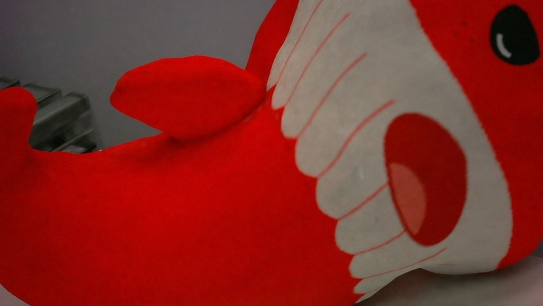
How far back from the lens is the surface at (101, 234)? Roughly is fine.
Roughly 0.26 m.
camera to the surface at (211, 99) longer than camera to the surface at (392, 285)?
No.
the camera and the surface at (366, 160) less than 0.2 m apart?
No.
